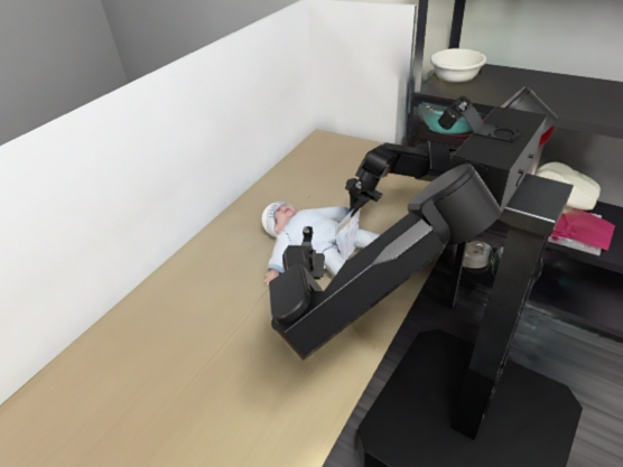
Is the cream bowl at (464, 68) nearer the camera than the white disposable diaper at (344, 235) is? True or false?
False.
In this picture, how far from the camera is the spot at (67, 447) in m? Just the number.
1.04
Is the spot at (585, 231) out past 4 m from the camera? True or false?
False.
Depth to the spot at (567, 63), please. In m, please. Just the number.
1.90
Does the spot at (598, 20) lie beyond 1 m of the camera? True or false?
True.
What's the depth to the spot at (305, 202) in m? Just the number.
1.75
